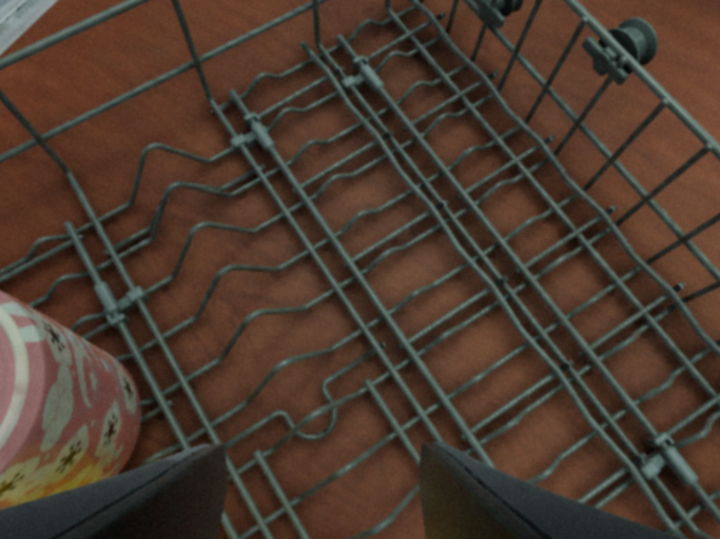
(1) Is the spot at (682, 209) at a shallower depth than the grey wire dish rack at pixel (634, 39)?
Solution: no
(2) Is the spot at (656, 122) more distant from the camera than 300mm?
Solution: yes
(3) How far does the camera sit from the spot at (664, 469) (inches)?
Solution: Roughly 12.0in from the viewpoint.
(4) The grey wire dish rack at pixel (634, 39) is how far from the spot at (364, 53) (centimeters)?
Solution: Somewhere around 17.7cm.
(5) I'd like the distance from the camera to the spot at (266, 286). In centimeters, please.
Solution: Close to 32.9cm.
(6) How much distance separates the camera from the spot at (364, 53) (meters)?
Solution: Depth: 0.389m.
